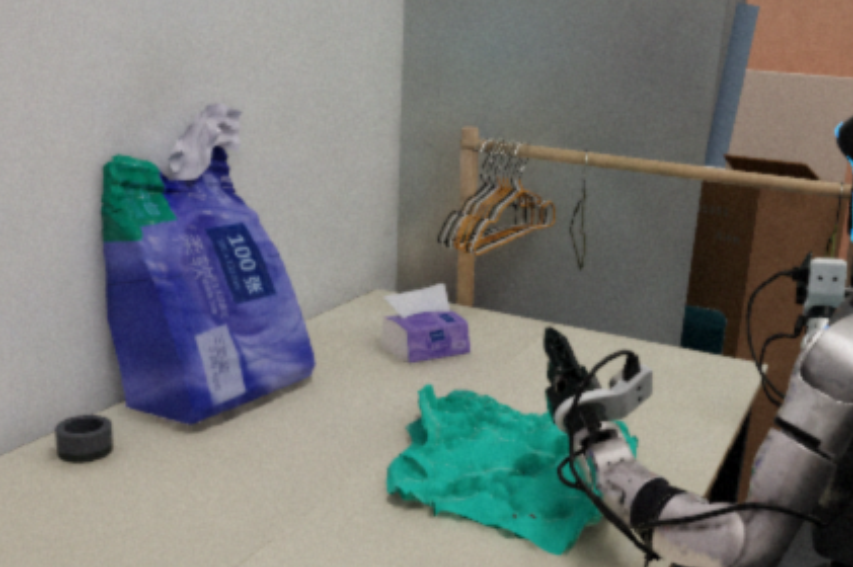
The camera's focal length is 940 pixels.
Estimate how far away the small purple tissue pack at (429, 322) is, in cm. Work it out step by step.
True size ≈ 13.3 cm
Edges: (383, 330), (461, 317)
Size in the image = √((461 - 383)² + (330 - 317)²) = 79 px
Depth = focal length × true size / size in the image = 940 × 13.3 / 79 = 158.3 cm
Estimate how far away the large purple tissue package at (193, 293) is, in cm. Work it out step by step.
True size ≈ 34.8 cm
Edges: (156, 166), (228, 408)
Size in the image = √((228 - 156)² + (408 - 166)²) = 252 px
Depth = focal length × true size / size in the image = 940 × 34.8 / 252 = 129.8 cm
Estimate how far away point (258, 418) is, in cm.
128.9
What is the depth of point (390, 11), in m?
1.795
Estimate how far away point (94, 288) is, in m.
1.241
